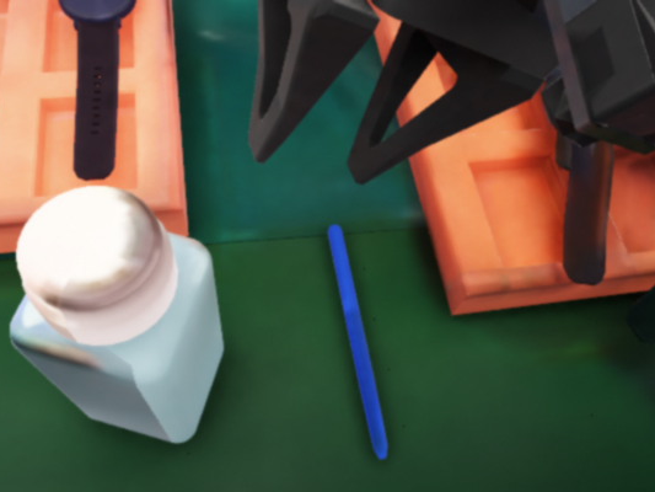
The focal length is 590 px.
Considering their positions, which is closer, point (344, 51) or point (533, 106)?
point (344, 51)

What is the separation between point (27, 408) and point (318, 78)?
0.674 ft

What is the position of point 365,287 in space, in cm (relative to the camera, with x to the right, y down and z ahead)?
(2.0, 2.2, 31.7)

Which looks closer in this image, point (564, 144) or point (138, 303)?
point (138, 303)

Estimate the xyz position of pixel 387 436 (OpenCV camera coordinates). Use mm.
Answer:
(28, 89, 280)

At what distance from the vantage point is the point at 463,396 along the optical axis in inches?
11.57

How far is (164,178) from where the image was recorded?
30.0 centimetres

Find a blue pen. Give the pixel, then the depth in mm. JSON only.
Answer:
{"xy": [349, 310], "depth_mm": 301}

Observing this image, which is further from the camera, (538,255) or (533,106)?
(533,106)

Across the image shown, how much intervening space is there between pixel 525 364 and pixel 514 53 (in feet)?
0.575

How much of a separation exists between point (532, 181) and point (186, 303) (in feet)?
0.748

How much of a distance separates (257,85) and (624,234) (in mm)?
227

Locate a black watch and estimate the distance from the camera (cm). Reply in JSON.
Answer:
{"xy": [96, 79], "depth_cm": 32.5}

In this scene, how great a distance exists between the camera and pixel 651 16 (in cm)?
11.0

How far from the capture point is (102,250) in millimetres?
164

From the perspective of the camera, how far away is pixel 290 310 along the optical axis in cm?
30.5

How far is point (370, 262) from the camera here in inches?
12.76

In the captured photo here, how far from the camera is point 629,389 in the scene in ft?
1.002

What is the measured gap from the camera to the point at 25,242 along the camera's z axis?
6.39 inches
